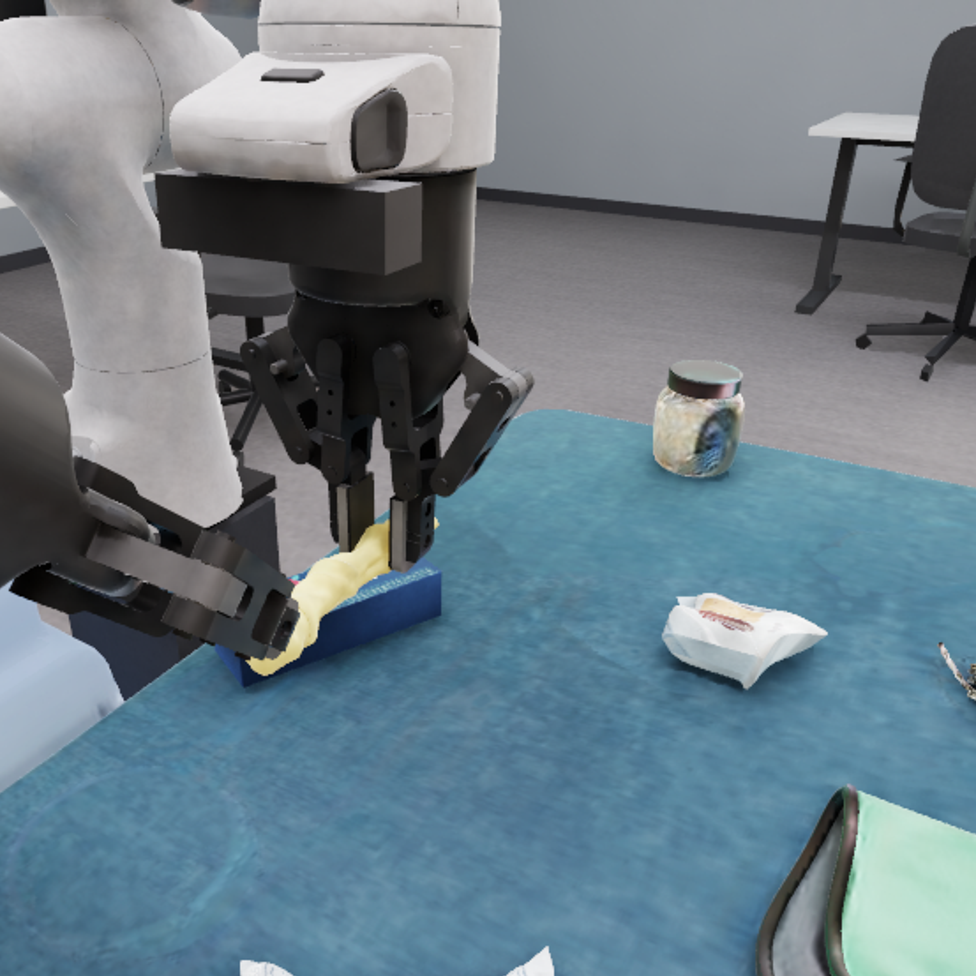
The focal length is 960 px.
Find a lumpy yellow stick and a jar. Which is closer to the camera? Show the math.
Lumpy yellow stick: pixel (313, 590), depth ≈ 39.7 cm
Jar: pixel (680, 445), depth ≈ 90.3 cm
Compare the depths: 39.7 < 90.3
Answer: lumpy yellow stick
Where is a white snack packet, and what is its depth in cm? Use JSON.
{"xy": [749, 632], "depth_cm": 62.3}
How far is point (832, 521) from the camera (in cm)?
84.3
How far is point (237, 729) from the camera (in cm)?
59.9
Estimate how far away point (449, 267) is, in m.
0.362
